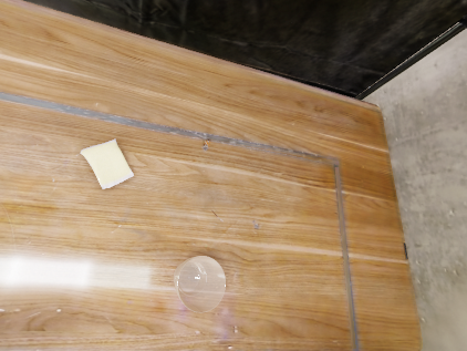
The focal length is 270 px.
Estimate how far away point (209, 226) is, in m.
0.626
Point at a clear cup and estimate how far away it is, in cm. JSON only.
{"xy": [200, 297], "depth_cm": 52.2}
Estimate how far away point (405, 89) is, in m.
0.882
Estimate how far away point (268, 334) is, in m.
0.588
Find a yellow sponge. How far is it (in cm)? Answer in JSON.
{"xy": [106, 175], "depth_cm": 57.3}
